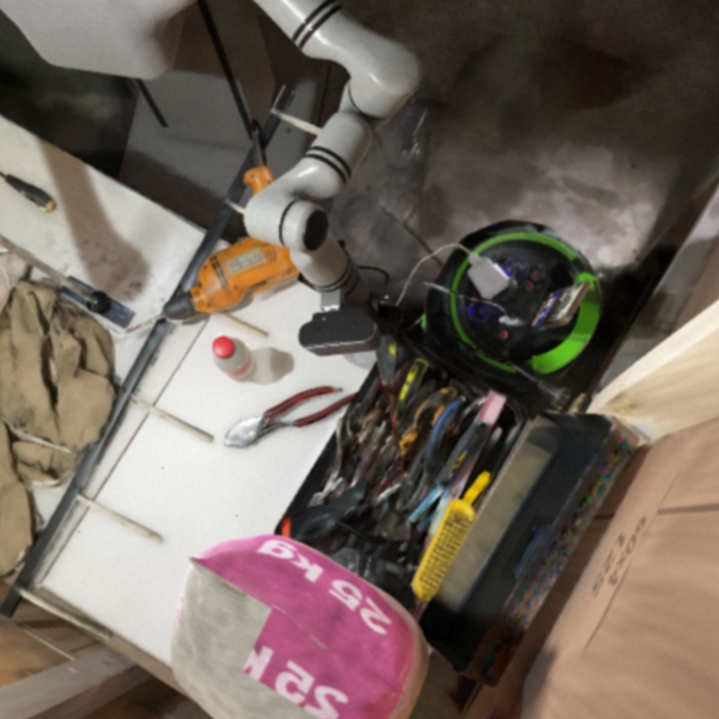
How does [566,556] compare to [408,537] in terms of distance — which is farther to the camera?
[408,537]

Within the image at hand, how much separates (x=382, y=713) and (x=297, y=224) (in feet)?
1.704

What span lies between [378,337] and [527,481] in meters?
0.362

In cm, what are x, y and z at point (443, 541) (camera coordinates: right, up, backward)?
(11.9, -25.8, -131.5)

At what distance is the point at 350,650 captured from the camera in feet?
2.911

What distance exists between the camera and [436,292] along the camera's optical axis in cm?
146.3

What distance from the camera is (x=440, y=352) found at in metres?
1.524

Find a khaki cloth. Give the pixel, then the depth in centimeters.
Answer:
[35, 407], 141.8 centimeters

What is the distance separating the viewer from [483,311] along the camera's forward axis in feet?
4.717

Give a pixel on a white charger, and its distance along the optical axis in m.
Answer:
(488,279), 1.439 m

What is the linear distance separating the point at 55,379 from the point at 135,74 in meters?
0.481

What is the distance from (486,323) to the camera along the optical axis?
144.4 centimetres

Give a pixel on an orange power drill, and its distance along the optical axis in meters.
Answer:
(240, 277), 1.435 meters

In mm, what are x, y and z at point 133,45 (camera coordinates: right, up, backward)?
(-307, 428, -1281)

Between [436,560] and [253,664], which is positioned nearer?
[253,664]

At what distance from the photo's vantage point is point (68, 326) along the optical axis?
1.466m

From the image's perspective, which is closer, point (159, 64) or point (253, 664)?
point (253, 664)

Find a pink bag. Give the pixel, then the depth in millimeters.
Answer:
(324, 661), 901 millimeters

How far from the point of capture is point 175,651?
105.8 cm

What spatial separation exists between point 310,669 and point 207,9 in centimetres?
106.4

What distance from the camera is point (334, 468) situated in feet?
4.447
